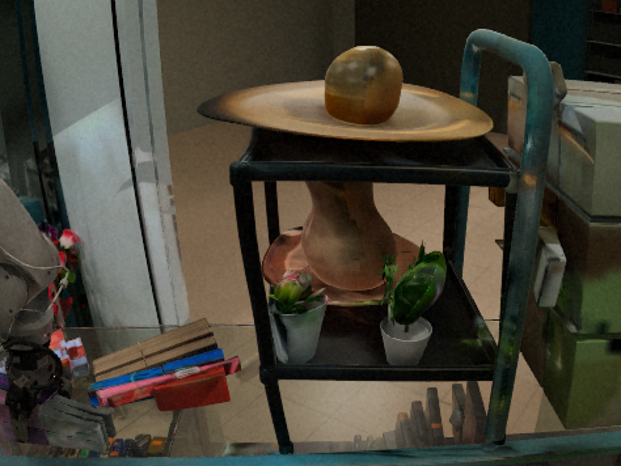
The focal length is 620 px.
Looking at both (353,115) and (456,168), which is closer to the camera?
(456,168)

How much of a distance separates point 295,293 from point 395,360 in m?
0.154

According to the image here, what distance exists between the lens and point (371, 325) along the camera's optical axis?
0.837m

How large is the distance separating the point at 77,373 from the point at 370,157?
0.614m

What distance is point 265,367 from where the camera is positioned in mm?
717

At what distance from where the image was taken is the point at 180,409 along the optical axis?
0.871 meters

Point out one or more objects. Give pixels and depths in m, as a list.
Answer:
- green plant (405, 305): 0.693 m
- golden-brown round dish (290, 115): 0.719 m
- light grey pot (300, 322): 0.709 m

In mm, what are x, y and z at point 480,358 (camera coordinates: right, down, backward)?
(220, 160, -762)

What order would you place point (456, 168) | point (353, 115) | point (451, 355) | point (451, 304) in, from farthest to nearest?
1. point (451, 304)
2. point (451, 355)
3. point (353, 115)
4. point (456, 168)

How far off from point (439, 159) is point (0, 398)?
0.679m

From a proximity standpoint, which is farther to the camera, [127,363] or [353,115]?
[127,363]

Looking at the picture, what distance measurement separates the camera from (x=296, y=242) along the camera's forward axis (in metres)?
0.957

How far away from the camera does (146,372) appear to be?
882 millimetres

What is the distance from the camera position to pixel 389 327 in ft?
2.466

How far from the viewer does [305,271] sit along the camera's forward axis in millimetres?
717

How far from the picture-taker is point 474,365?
0.718 m

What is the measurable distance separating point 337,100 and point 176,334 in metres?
0.489

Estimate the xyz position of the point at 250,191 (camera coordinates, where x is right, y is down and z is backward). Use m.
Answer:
(-0.062, -0.043, -0.638)
